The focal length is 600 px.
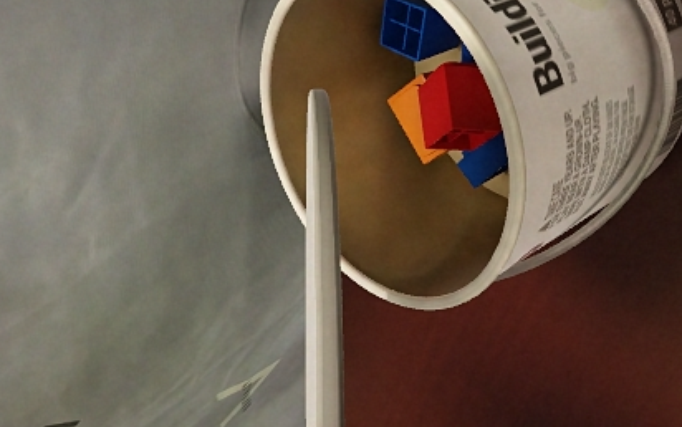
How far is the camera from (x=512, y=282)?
1.470ft

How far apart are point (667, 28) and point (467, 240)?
14.6 centimetres

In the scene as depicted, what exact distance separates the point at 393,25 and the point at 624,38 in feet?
0.466

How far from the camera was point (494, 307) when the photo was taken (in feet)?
1.549

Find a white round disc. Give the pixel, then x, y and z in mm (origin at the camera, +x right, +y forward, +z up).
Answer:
(318,278), at (-4, 118, -13)

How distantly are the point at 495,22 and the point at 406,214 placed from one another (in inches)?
6.60

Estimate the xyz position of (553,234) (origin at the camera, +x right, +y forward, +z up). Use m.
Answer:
(0.098, 0.286, -0.009)

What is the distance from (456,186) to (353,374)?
1.126 ft

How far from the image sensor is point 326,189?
0.421ft

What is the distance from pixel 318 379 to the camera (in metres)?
0.112

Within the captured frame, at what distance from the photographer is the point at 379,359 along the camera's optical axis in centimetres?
62.7

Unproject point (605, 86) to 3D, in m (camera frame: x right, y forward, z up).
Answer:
(0.110, 0.259, 0.053)

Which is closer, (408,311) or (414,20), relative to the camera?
(414,20)

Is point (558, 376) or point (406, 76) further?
point (558, 376)

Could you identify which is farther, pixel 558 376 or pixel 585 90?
pixel 558 376

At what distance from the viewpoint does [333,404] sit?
0.110 m

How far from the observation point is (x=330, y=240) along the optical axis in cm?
12.1

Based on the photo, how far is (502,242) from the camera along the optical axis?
0.248 m
